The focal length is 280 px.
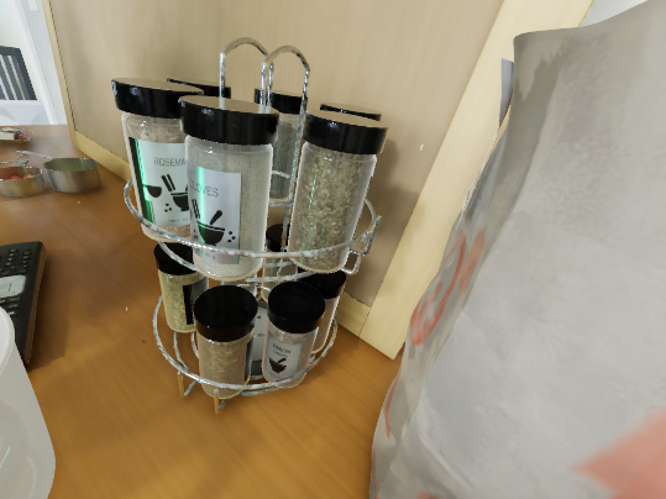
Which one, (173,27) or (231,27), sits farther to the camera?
(173,27)

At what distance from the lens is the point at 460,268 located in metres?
0.171

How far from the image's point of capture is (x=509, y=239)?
0.120m

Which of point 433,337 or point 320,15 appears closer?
point 433,337

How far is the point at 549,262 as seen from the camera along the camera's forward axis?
11.1 centimetres

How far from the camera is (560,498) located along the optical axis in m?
0.129

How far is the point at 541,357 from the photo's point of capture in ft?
0.384

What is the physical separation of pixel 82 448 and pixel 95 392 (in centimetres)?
4.4

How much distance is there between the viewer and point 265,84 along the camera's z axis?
0.142 metres

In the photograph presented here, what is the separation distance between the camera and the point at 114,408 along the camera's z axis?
200 millimetres

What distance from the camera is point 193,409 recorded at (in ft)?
0.712

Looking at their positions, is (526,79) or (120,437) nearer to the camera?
(526,79)

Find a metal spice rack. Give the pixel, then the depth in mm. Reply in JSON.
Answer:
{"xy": [257, 351], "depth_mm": 270}

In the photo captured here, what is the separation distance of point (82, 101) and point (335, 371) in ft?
2.509

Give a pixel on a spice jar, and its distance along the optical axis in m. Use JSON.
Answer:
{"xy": [221, 357], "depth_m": 0.185}

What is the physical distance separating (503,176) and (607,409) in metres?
0.093

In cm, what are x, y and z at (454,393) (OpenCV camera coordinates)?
(5.8, 7.3, 14.7)

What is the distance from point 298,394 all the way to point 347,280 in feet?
0.421

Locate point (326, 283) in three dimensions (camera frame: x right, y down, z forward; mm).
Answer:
(-9, 29, 234)
